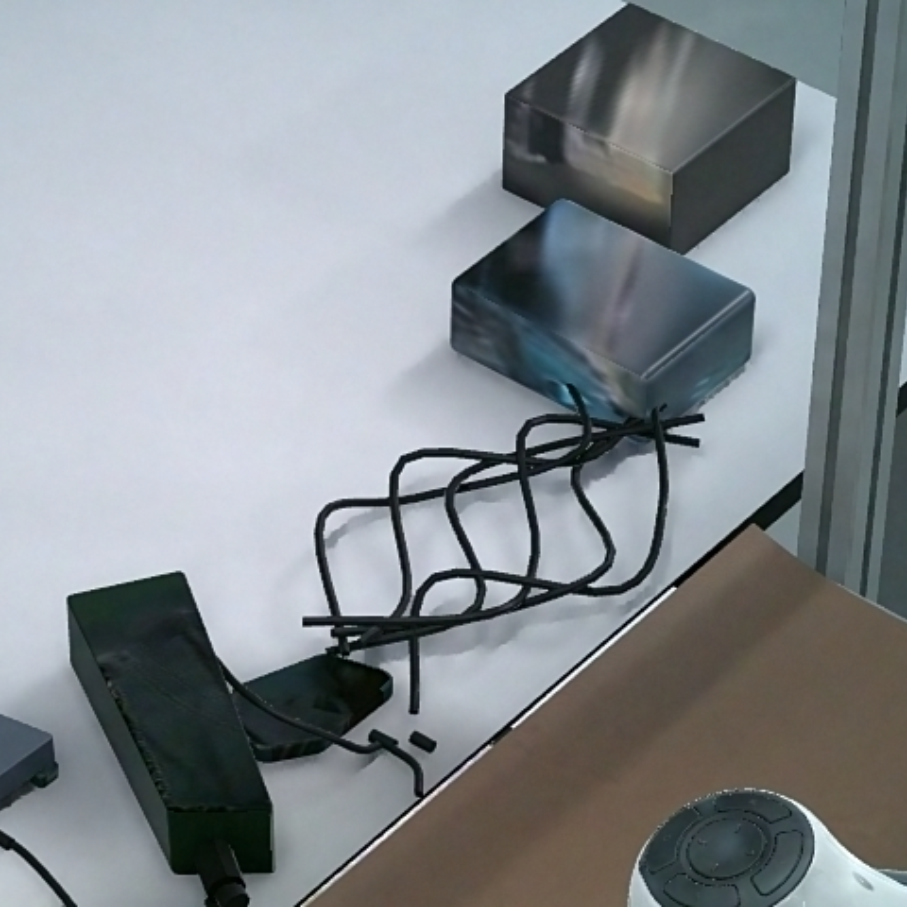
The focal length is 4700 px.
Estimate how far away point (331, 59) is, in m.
3.282
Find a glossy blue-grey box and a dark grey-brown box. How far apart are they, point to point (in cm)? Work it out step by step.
Glossy blue-grey box: pixel (554, 293), depth ≈ 298.0 cm
Dark grey-brown box: pixel (696, 114), depth ≈ 309.3 cm
Offset in the image plane ≈ 15.8 cm
Depth offset = 309.3 - 298.0 = 11.3 cm
Straight-line distance = √(offset in the image plane² + depth offset²) = √(15.8² + 11.3²) = 19.4 cm
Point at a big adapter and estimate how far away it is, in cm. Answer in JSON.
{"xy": [197, 824], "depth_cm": 264.2}
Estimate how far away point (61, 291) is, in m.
3.083
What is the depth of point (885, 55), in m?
2.637
